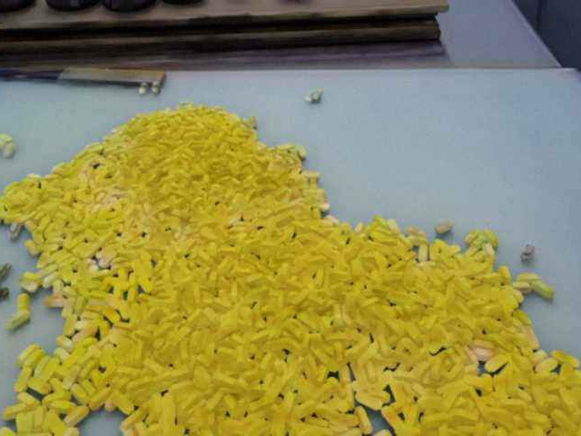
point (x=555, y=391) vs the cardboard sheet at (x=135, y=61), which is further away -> The cardboard sheet at (x=135, y=61)
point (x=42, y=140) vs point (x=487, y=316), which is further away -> Point (x=42, y=140)
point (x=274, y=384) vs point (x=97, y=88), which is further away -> Point (x=97, y=88)
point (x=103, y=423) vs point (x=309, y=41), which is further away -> Point (x=309, y=41)
